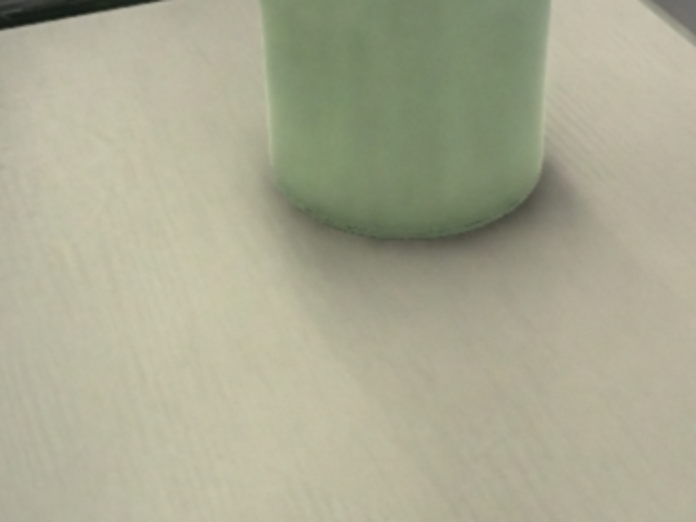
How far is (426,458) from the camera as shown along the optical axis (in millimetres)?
343

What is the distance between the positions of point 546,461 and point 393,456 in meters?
0.045

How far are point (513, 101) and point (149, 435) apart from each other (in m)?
0.165

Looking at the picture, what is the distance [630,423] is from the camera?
349 millimetres

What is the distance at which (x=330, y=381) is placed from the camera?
0.369m

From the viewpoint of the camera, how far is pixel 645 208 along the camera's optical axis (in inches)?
17.00

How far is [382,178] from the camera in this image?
1.333 feet

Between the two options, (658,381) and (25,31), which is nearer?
(658,381)

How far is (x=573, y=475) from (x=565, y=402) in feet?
0.095

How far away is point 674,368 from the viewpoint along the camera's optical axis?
36.7cm

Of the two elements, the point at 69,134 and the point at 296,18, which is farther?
the point at 69,134

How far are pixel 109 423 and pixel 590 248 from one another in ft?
0.579

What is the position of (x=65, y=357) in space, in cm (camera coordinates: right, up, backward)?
(-9.0, -3.1, -38.3)

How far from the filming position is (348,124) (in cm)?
39.7

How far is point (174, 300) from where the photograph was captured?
40.2 centimetres

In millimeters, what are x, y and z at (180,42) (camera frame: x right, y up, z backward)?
(-75, 98, -539)

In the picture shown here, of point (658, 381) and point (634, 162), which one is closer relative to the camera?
point (658, 381)
